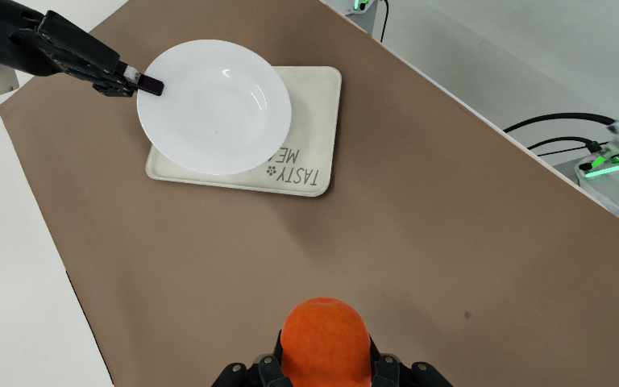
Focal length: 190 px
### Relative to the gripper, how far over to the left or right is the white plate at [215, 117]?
16.9 cm left or so.

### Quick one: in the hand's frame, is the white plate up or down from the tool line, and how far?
Should be 27.5 cm up.

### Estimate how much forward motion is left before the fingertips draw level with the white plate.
Approx. 11.0 cm.

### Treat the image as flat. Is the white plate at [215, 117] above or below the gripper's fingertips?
The white plate at [215, 117] appears above the gripper's fingertips in the image.

